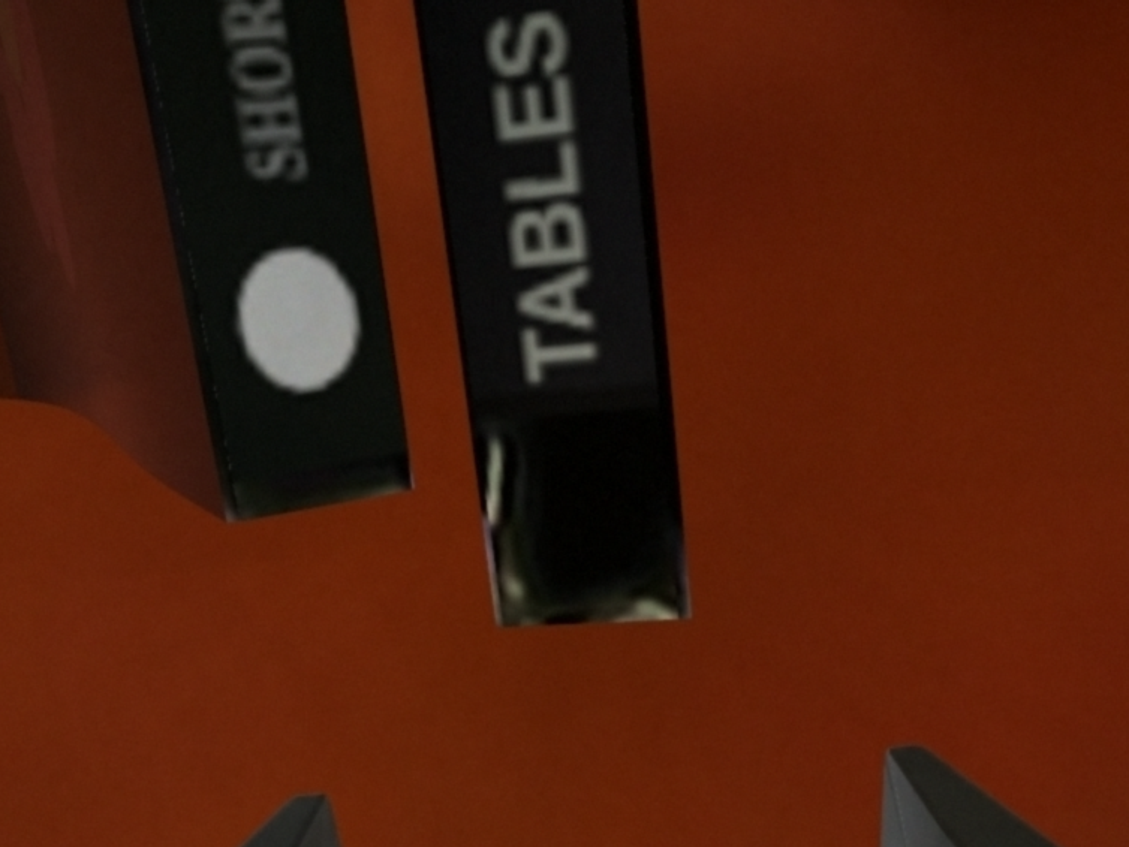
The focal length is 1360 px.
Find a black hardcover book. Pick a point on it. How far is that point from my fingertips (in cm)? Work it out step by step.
Where the fingertips would meet: at (610, 826), depth ≈ 11.4 cm
Black hardcover book: at (562, 297), depth ≈ 11.9 cm
Forward = object depth - fingertip depth = 11.9 - 11.4 = 0.5 cm
Right of the fingertips ≈ -0.4 cm
Down from the fingertips ≈ -4.5 cm
Total distance = √(forward² + right² + down²) = √(0.5² + (-0.4)² + (-4.5)²) = 4.5 cm
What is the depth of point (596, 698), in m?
0.32
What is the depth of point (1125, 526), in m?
0.31
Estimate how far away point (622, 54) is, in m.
0.11
